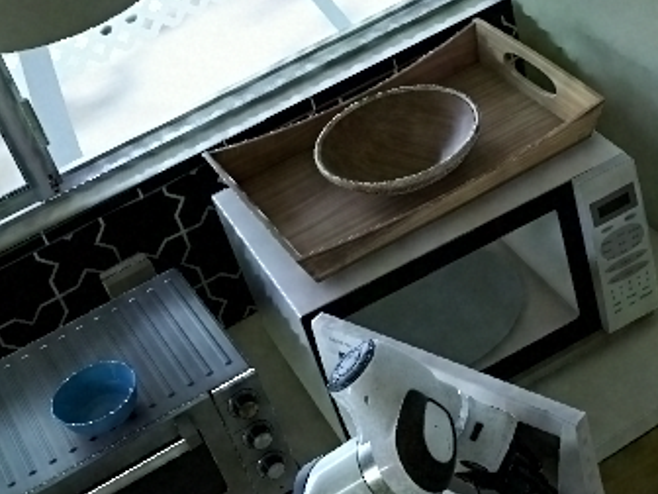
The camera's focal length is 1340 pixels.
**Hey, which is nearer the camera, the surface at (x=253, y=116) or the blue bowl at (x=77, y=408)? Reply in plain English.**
That would be the blue bowl at (x=77, y=408).

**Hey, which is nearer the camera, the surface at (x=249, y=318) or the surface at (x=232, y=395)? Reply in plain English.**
That would be the surface at (x=232, y=395).

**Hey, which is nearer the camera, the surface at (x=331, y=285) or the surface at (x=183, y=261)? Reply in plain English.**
That would be the surface at (x=331, y=285).

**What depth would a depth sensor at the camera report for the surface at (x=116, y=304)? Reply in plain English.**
Around 2.01 m.

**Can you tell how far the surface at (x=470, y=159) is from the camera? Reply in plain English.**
Its depth is about 1.94 m.

